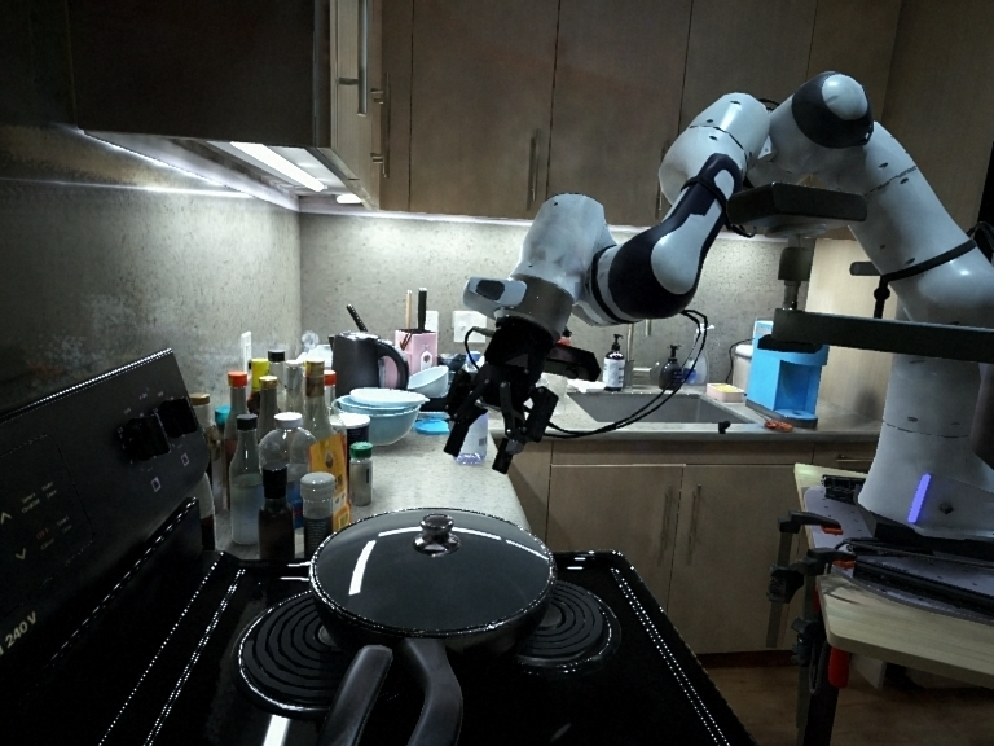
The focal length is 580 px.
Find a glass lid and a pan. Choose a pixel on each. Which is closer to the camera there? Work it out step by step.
Glass lid: at (473, 589), depth ≈ 58.4 cm
Pan: at (351, 706), depth ≈ 39.1 cm
Comparison: 39.1 < 58.4
Closer: pan
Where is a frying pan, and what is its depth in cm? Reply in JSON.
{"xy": [444, 666], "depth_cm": 47.9}
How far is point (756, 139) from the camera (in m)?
0.799
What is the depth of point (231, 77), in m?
0.665
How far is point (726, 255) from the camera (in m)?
2.273
